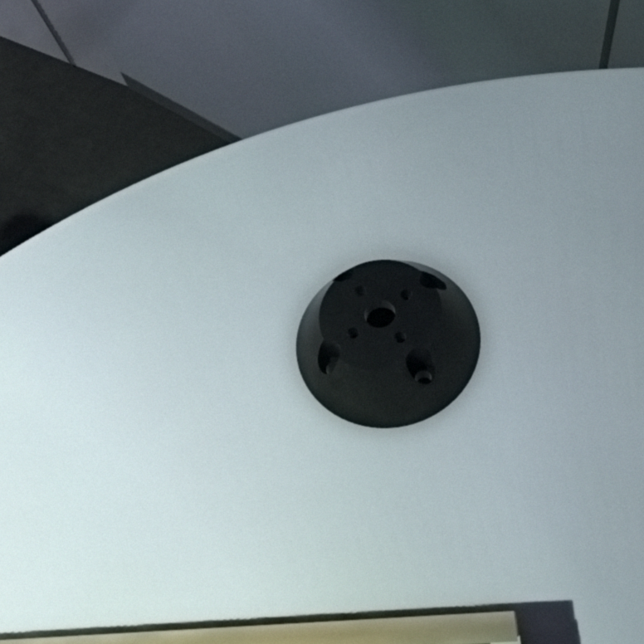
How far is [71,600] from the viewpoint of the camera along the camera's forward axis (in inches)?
12.76

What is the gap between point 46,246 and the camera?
0.399m

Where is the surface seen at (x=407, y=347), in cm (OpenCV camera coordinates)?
(3.2, 0.9, 31.9)

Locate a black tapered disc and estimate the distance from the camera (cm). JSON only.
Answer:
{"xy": [447, 347], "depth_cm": 32.4}

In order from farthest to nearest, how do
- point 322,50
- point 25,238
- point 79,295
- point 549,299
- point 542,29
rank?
point 25,238, point 322,50, point 542,29, point 79,295, point 549,299

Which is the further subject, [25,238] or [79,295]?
[25,238]

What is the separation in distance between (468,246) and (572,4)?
0.635 m

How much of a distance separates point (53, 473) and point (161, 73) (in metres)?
1.499

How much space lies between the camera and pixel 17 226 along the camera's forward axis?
178.5 cm

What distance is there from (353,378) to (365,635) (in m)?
0.100

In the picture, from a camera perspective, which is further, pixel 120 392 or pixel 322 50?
pixel 322 50

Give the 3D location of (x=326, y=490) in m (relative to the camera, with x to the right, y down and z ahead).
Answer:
(0.002, 0.064, 0.326)

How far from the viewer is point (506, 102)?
1.279 feet

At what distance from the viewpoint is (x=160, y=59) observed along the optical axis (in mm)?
1668

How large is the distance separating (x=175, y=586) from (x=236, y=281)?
12.9cm

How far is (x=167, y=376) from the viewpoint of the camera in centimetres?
35.9

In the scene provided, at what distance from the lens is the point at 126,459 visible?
1.134 feet

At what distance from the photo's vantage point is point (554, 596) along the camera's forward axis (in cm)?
29.7
